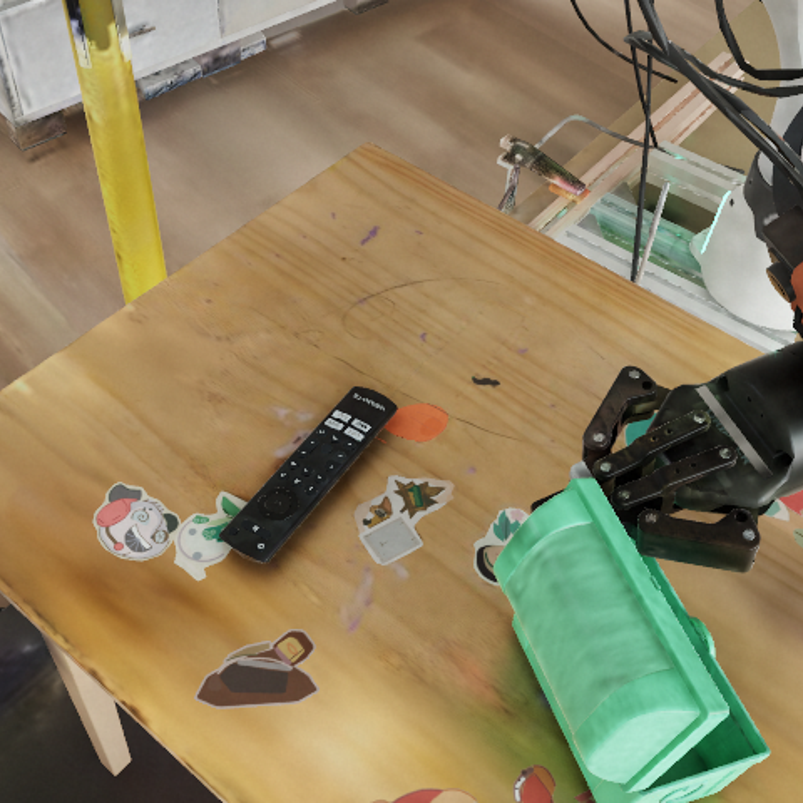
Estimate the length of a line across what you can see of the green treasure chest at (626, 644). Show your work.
Real size ≈ 9.3 cm
Opposite edges: (542, 688), (687, 613)
Size in the image = sqrt((687 - 542)^2 + (688 - 613)^2) = 163 px
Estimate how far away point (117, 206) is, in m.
1.341
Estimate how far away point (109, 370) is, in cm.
77.3
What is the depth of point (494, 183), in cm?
244.9
